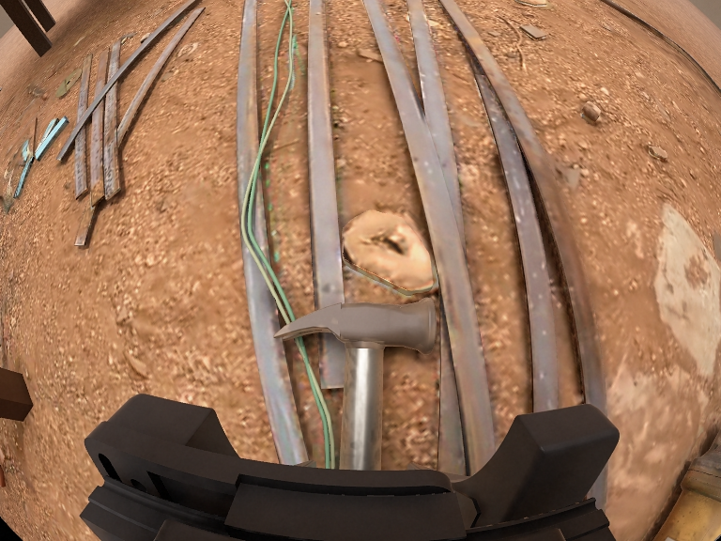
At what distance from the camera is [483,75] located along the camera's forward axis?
239 mm

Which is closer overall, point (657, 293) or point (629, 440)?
point (629, 440)

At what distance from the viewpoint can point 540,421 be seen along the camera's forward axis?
0.045m

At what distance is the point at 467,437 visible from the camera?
0.156 metres

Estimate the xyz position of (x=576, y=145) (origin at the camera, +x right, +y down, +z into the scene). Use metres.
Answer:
(0.193, -0.112, 0.220)

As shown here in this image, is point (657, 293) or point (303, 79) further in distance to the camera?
point (303, 79)

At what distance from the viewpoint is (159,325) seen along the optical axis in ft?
0.631

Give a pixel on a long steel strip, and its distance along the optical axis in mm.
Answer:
(250, 143), 218 mm

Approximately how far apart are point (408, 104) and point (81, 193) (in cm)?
32.4

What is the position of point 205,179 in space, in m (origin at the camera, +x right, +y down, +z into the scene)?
(-0.124, -0.072, 0.223)

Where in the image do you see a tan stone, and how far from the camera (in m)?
(405, 254), 0.189 m

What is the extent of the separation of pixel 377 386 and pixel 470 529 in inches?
5.00

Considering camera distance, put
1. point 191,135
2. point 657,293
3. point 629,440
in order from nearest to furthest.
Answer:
point 629,440 < point 657,293 < point 191,135

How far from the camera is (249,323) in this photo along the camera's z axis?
0.631 ft

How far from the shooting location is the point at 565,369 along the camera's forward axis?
0.169 metres

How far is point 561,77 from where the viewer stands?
9.73 inches

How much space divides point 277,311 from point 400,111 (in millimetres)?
170

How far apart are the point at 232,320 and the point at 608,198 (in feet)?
1.002

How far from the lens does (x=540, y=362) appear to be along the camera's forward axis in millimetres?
168
